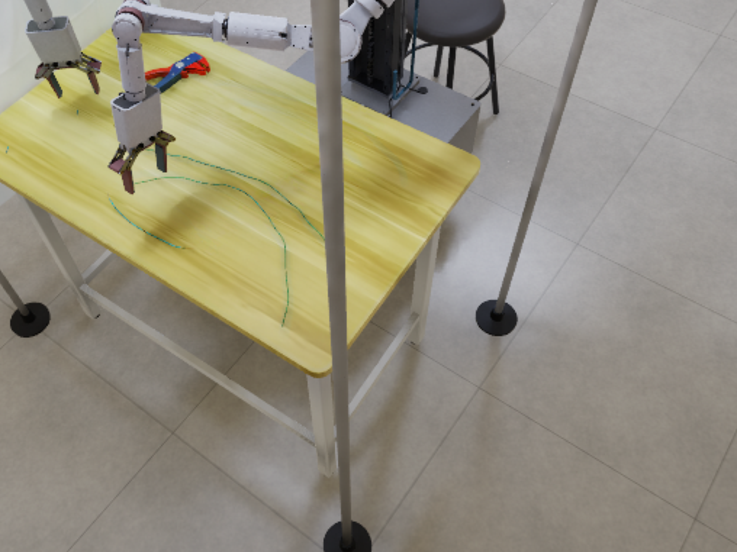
The camera is separated from the stool near (456, 13) by seven feet.
A straight line from the point at (135, 44) to the point at (216, 419) would be four feet long.
Looking through the camera, the point at (350, 365) is about seven feet away.
The depth of the point at (216, 419) is seven feet.
Taking depth into account, the point at (437, 216) and the stool near (456, 13) are three feet apart.
The scene depth at the point at (572, 441) is seven feet.
From the lens, the point at (121, 473) is about six feet away.
The camera sees the point at (184, 320) at a depth of seven feet.
